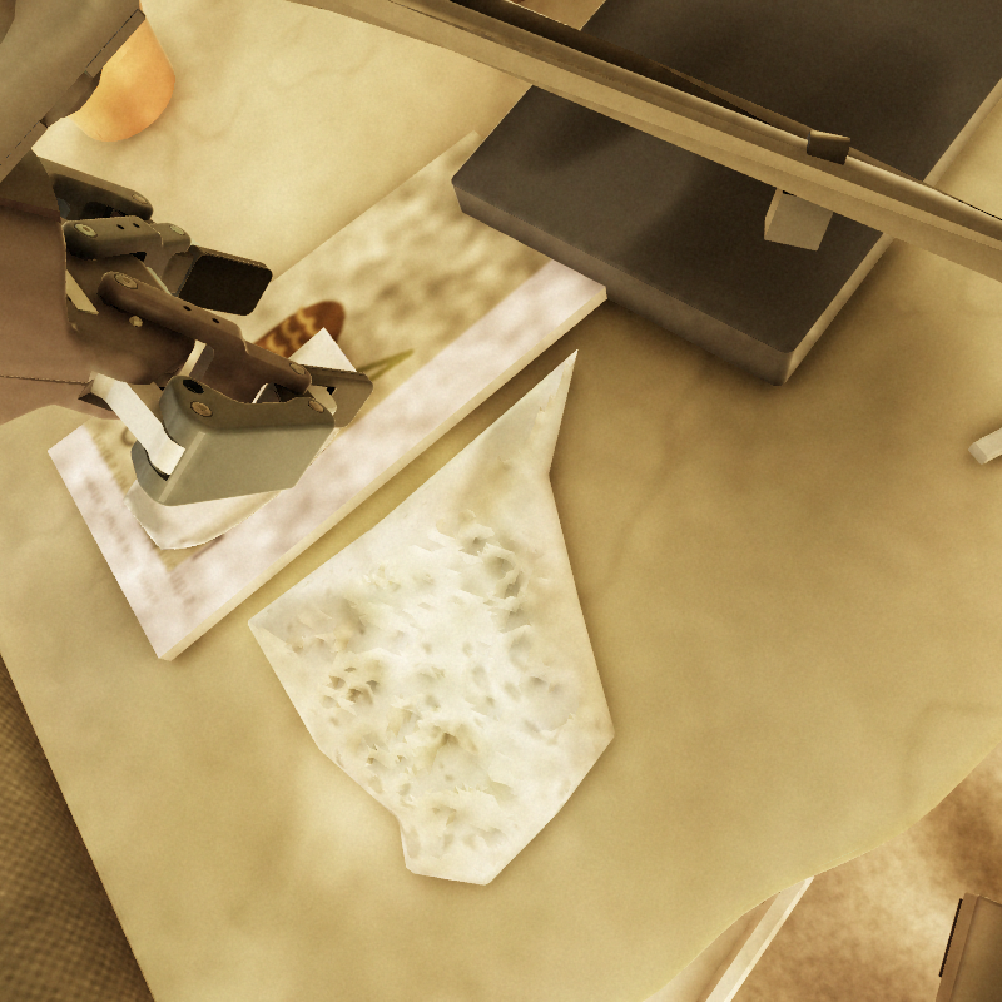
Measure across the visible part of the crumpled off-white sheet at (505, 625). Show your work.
Physical size ≈ 11.3 cm
Edge pixels: (403, 501), (606, 747)
Apparent size = sqrt((606 - 403)^2 + (747 - 501)^2) = 319 px
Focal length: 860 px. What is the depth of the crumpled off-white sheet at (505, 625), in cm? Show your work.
Distance = focal length * physical size / apparent size = 860 * 11.3 / 319 = 30.5 cm
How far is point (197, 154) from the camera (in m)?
0.437
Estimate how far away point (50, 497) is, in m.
0.397
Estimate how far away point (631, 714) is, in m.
0.300
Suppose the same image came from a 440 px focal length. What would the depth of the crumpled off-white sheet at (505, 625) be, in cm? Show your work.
Distance = focal length * physical size / apparent size = 440 * 11.3 / 319 = 15.6 cm
